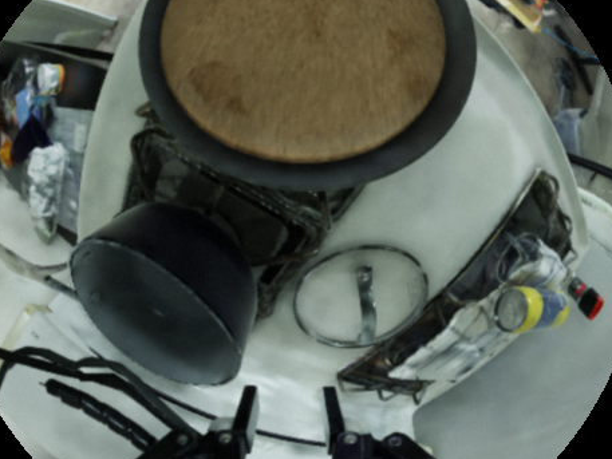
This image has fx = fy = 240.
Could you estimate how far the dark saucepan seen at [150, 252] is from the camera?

About 0.115 m.

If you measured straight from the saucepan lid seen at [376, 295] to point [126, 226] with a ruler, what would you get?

About 0.240 m.

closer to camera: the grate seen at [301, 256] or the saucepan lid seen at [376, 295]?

The grate.

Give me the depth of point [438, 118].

About 0.119 m.

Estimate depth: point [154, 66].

About 0.105 m.

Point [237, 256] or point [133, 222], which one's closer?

Point [133, 222].

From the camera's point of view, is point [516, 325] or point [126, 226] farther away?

Point [516, 325].

